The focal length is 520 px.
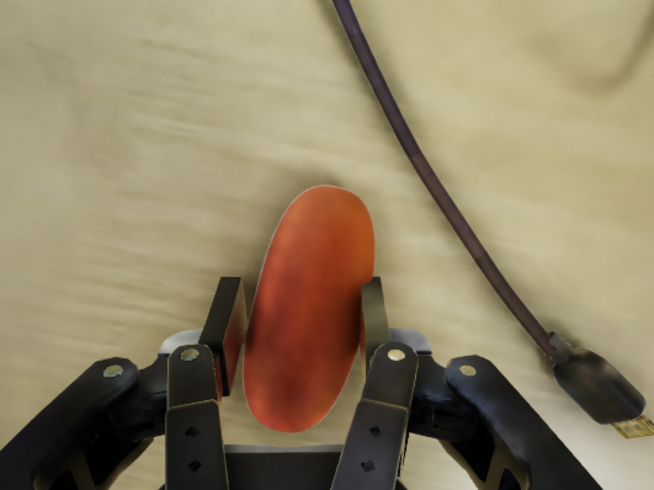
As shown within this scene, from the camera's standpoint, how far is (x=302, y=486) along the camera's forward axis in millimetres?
107

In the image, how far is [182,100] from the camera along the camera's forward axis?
7.67 inches

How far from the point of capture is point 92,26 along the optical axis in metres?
0.194

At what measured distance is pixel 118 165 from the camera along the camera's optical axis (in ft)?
0.637

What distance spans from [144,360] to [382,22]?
154 mm

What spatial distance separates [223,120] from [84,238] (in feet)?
0.222

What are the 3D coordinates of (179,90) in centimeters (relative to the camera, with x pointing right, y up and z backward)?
(-5.4, 5.7, -19.5)

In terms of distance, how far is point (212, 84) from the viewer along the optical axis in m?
0.195

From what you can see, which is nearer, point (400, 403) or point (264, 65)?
point (400, 403)

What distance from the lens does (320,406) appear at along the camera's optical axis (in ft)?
0.563

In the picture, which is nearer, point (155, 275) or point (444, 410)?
point (444, 410)

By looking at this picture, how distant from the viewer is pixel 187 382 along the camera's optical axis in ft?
0.426

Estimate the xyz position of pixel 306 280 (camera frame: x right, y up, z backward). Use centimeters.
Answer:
(-0.7, -1.1, -16.9)

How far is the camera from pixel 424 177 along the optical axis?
0.193 meters

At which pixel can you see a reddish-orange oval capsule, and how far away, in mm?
(315, 297), 169 mm

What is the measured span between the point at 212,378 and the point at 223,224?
77 mm

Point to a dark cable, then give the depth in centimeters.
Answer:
(605, 395), 18.1 centimeters

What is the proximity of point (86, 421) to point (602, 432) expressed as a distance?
18.5 centimetres

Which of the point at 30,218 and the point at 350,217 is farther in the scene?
the point at 30,218
